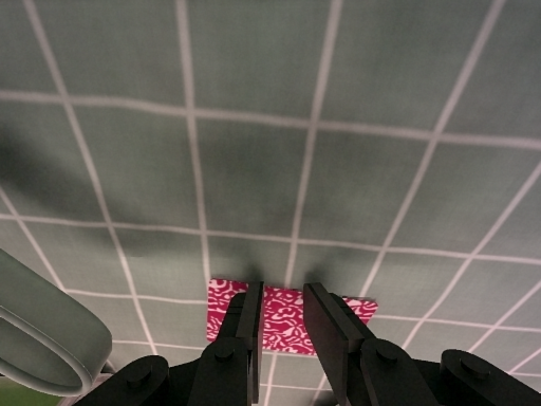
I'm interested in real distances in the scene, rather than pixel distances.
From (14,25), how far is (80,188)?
4.9 centimetres

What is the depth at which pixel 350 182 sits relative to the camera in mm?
74

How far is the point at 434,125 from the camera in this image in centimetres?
6.3

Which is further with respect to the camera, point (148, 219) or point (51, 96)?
point (148, 219)

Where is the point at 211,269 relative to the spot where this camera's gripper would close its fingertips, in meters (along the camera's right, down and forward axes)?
(-0.035, -0.016, 0.007)

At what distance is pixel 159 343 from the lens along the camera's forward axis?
0.430ft

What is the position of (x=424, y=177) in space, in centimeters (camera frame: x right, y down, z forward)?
(5.4, -0.9, 7.1)

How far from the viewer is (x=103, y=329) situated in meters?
0.064

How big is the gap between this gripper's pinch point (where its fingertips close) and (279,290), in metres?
0.010

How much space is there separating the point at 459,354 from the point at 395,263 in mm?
41

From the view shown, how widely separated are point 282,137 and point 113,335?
16.0 cm

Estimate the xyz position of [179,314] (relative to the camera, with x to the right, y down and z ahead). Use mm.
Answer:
(-52, 63, 115)

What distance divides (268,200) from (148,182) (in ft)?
0.150

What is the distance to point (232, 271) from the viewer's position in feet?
0.321

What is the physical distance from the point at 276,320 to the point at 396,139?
0.343 ft

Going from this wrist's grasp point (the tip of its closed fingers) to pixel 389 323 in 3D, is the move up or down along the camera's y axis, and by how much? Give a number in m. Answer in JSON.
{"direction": "down", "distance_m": 0.020}

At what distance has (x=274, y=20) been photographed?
52mm

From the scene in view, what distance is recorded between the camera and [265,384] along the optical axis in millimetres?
156

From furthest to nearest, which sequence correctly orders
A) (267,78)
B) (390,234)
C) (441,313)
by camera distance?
(441,313) → (390,234) → (267,78)

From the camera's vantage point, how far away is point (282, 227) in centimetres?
8.5

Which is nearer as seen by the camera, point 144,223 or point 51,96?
point 51,96

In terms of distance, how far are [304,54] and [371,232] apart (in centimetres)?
6.7

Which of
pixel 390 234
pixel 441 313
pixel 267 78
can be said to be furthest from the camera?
pixel 441 313

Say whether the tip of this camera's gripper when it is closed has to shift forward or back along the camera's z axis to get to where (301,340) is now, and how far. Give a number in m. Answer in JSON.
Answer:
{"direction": "forward", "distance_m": 0.030}

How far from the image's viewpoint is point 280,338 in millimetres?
121

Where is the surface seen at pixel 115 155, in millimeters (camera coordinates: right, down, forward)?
(-54, -17, 72)
